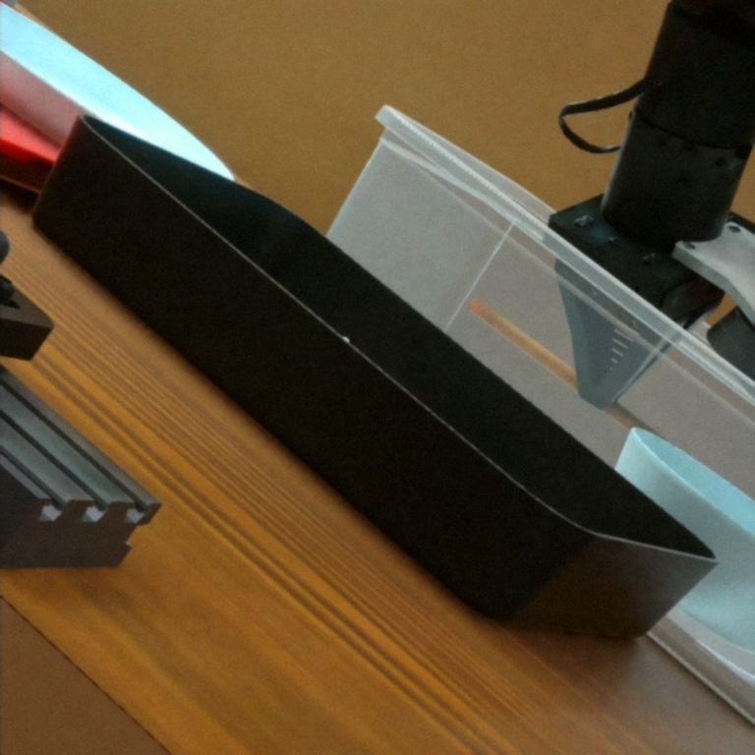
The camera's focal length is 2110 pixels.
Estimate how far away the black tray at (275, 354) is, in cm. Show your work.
True size ≈ 28.6 cm
Edge pixels: (61, 150), (651, 627)
Apparent size = √((651 - 61)² + (627 - 150)²) = 759 px
Depth = focal length × true size / apparent size = 2110 × 28.6 / 759 = 79.5 cm
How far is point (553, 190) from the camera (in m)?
1.26
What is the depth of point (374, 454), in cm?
72.0
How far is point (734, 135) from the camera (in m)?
0.94
